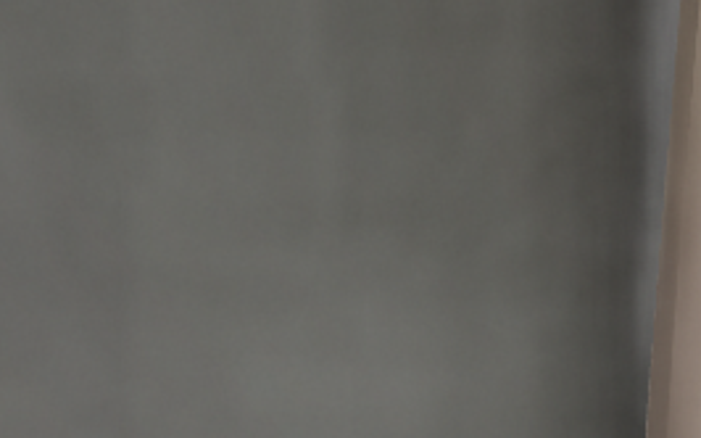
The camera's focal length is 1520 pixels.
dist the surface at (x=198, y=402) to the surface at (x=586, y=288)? 2.9 cm
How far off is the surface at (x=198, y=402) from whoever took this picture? 10.8 cm
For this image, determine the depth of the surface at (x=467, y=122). 9.7 cm
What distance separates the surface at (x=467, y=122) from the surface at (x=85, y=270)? 2.8 cm
